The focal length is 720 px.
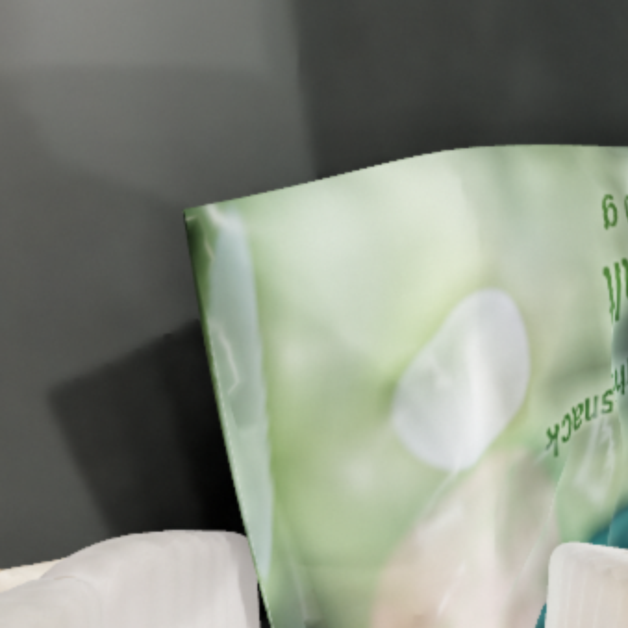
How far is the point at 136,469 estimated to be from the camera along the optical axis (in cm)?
10.5

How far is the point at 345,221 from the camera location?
3.43 inches

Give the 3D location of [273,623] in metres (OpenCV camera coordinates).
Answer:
(-0.007, 0.042, 0.093)

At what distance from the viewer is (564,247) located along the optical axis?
0.439 ft

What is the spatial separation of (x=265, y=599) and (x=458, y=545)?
32 mm

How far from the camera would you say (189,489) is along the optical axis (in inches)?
4.34

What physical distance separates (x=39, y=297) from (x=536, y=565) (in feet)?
0.34

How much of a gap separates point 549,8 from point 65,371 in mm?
143

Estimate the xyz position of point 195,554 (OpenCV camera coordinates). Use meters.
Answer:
(-0.014, 0.026, 0.077)

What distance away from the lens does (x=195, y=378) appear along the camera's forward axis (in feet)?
0.37

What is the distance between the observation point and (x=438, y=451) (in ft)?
0.33

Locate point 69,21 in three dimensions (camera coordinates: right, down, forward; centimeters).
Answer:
(-3.8, -4.3, 9.8)

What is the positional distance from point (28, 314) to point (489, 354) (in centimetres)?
7.1

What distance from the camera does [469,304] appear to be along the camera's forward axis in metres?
0.11

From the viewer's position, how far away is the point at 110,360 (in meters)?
0.10

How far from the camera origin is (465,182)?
111 millimetres
